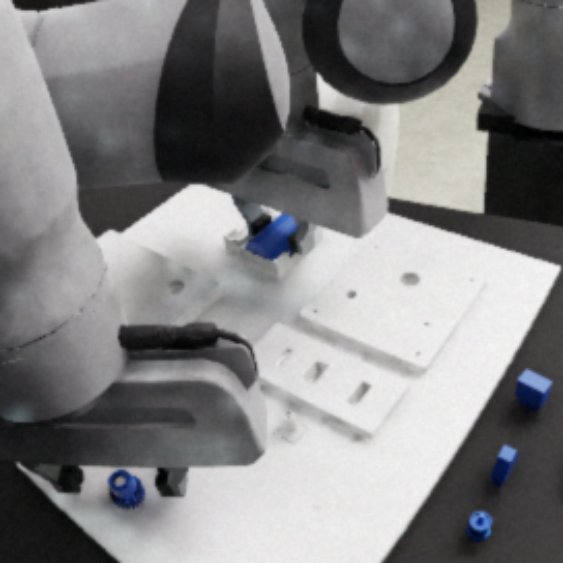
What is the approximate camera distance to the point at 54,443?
323mm

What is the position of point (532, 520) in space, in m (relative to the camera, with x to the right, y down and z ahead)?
(0.147, 0.149, 0.343)

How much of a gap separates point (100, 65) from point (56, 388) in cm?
14.1

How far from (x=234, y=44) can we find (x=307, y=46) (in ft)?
0.307

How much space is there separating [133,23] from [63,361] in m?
0.150

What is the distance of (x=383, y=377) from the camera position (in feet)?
1.408

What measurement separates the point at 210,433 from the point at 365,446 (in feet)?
0.429

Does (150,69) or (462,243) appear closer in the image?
(150,69)

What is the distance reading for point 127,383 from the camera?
0.944 feet

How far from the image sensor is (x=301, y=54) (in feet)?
1.363

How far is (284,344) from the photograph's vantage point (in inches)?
18.34

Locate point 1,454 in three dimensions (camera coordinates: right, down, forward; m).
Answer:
(-0.161, 0.105, 0.334)

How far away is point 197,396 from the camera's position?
0.289 metres

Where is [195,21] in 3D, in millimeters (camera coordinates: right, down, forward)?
(-38, -109, 250)

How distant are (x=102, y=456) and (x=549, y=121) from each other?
0.571m

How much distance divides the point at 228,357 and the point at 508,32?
1.791ft

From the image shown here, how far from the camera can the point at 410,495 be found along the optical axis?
36.6cm

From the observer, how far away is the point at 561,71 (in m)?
0.605

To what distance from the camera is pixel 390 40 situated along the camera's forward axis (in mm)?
305
